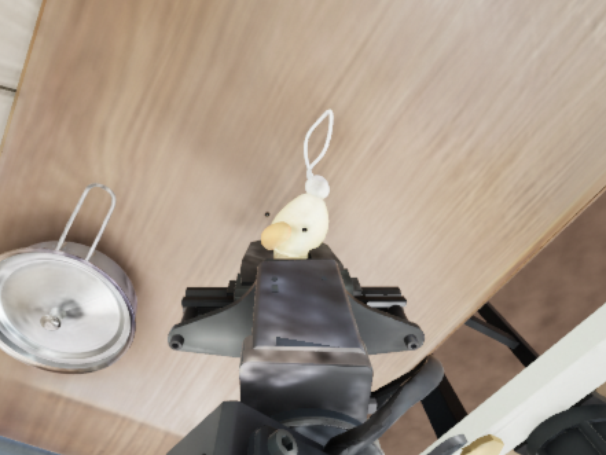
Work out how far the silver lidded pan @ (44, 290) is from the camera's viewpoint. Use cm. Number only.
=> 20.8
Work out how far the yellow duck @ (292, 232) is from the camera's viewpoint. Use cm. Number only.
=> 16.5
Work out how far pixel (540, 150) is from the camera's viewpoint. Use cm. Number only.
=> 22.1
